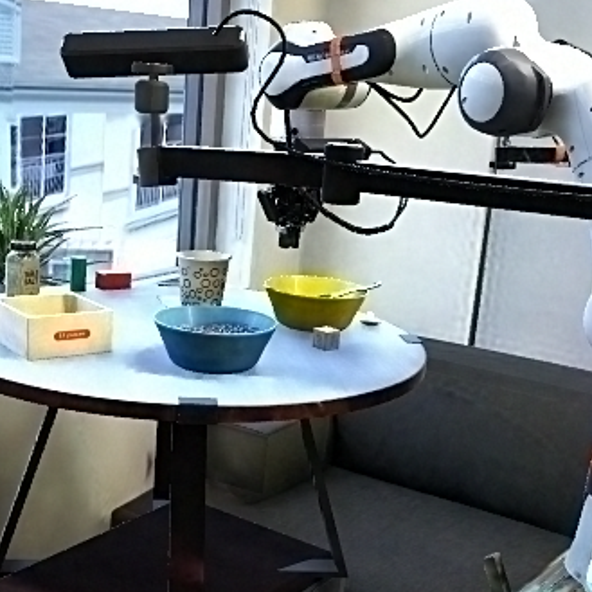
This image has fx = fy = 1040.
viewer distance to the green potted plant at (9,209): 218 cm
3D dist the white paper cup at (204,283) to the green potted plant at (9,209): 71 cm
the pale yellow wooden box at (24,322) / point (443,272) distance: 184 cm
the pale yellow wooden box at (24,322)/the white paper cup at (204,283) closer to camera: the pale yellow wooden box
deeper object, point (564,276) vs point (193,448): point (564,276)
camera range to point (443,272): 307 cm
